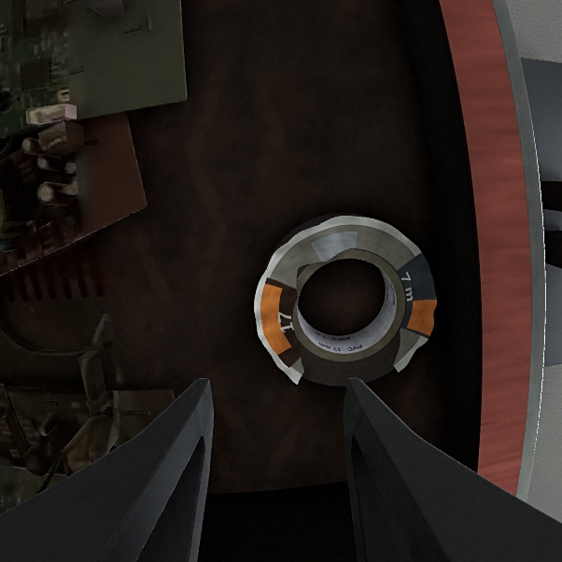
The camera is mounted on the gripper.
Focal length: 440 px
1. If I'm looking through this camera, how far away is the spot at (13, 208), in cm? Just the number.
13
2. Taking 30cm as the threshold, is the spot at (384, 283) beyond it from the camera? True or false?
False.
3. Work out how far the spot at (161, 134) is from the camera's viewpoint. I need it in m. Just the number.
0.15
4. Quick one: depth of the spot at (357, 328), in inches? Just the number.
7
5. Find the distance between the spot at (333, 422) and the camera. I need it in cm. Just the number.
18
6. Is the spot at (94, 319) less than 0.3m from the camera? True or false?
True.
